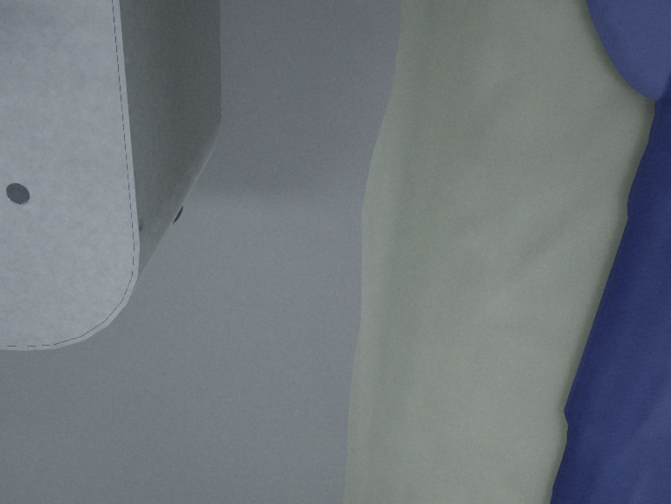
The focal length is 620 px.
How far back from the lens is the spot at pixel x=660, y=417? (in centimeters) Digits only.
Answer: 18.3
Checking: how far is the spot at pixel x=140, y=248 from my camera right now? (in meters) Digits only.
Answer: 0.349
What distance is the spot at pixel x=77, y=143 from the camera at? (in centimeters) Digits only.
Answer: 31.9
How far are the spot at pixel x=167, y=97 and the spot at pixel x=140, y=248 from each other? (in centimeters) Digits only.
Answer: 10.0
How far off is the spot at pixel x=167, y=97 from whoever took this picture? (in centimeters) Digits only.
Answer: 38.3
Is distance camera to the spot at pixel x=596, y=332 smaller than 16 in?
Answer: yes
